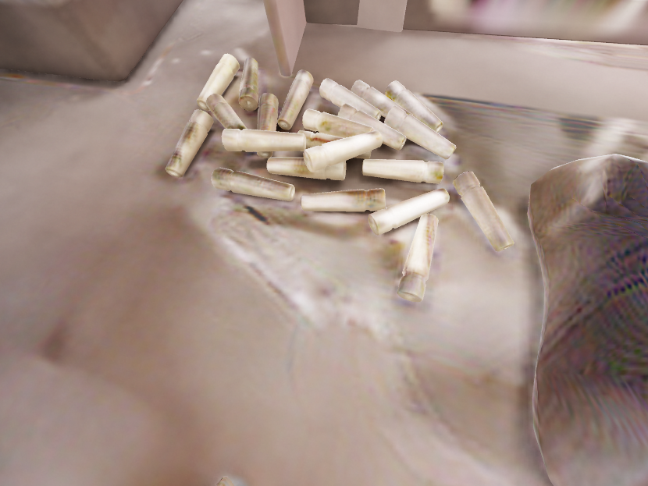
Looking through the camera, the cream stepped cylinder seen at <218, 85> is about 10.6 centimetres away.
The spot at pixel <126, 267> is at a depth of 8.5 centimetres.
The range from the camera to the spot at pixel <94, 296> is 8.3 centimetres.
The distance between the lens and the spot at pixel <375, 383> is 6.5 centimetres.
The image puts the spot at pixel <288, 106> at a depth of 9.7 centimetres.
